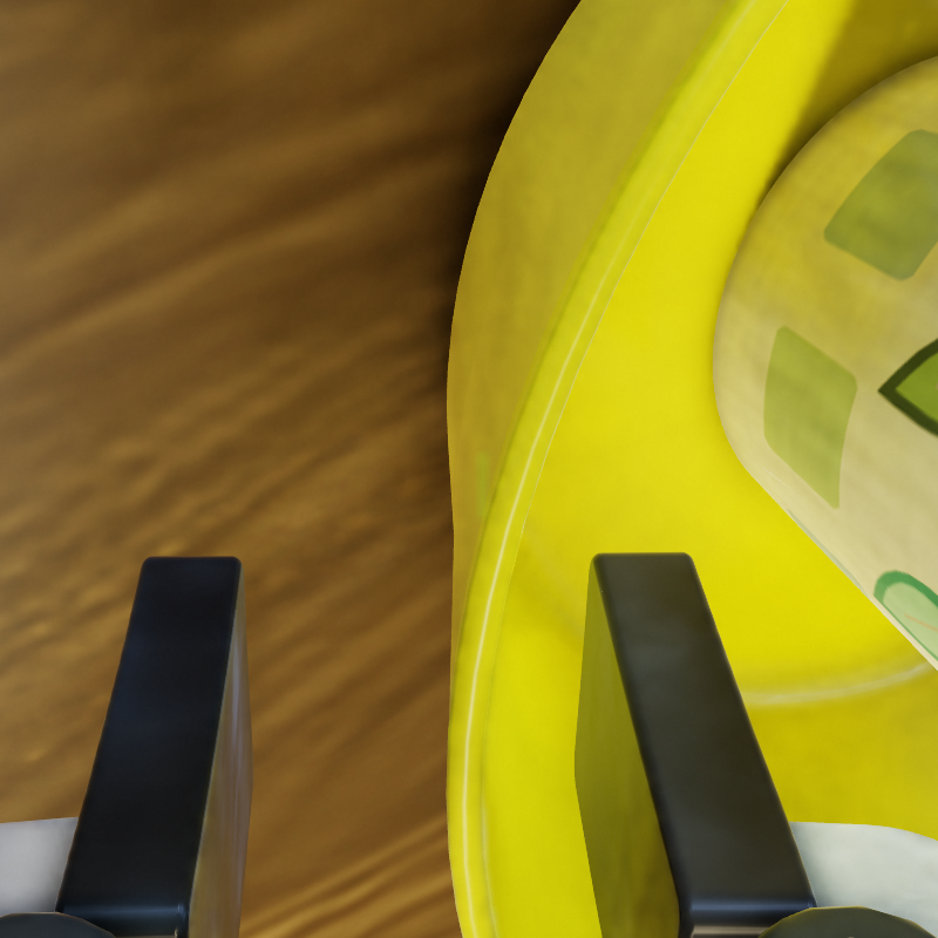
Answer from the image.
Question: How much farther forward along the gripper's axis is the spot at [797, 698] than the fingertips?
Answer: 7.3cm

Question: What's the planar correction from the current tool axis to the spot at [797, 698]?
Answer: right by 5.3cm, then down by 5.8cm

